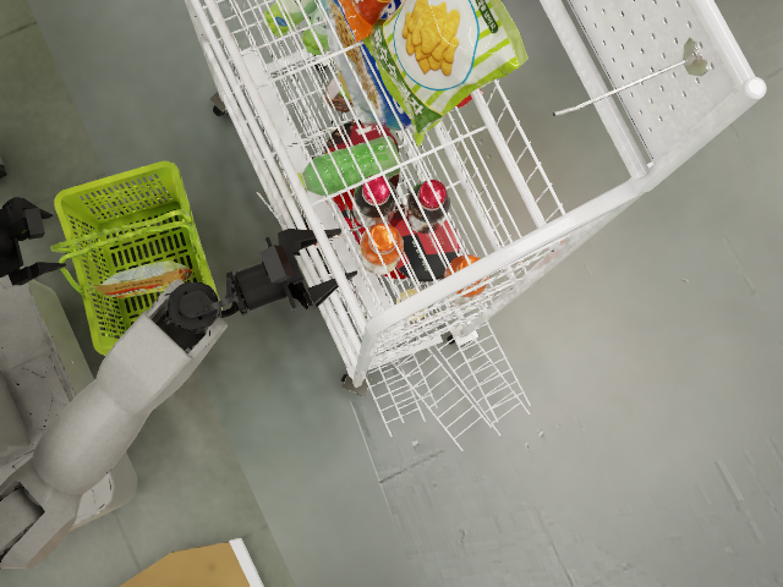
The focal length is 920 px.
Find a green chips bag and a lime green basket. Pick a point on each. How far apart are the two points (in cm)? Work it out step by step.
Green chips bag: at (448, 67), depth ≈ 100.7 cm
Lime green basket: at (77, 206), depth ≈ 188.8 cm
Gap in the image plane ≈ 71.1 cm
Depth gap = 188.8 - 100.7 = 88.1 cm
Straight-line distance = sqrt(gap in the image plane^2 + depth gap^2) = sqrt(71.1^2 + 88.1^2) = 113.2 cm
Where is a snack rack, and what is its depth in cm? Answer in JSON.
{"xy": [667, 144], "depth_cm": 72.6}
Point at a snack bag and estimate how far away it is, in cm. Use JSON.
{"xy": [148, 279], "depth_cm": 179.5}
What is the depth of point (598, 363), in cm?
201.3
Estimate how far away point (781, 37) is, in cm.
214.8
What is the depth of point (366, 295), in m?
1.626
